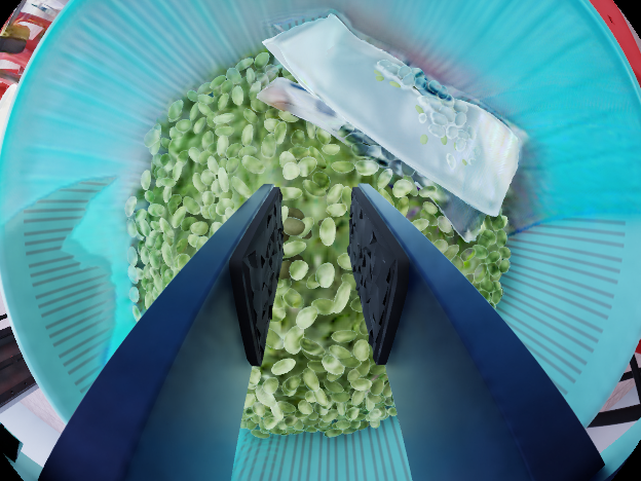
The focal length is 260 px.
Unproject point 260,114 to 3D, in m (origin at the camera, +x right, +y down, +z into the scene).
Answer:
(-0.045, -0.095, 0.178)

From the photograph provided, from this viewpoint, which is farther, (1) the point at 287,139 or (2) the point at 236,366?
(1) the point at 287,139

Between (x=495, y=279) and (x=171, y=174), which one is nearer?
(x=495, y=279)

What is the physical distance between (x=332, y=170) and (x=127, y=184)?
0.180 metres

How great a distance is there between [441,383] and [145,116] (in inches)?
9.92

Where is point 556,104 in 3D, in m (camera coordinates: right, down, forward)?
(0.152, -0.087, 0.103)

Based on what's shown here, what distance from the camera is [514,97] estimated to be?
0.130 m

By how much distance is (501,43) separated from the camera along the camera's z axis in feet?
0.353

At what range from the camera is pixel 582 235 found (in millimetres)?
111

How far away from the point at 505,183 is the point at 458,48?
10.4cm

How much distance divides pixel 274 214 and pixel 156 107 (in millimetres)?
199

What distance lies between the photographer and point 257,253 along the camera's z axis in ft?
0.158

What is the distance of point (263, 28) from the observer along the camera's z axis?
162 mm

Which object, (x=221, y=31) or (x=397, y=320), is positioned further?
(x=221, y=31)

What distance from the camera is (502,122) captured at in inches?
6.02

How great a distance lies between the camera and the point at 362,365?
0.421 feet

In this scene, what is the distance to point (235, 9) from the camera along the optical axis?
13.7 cm
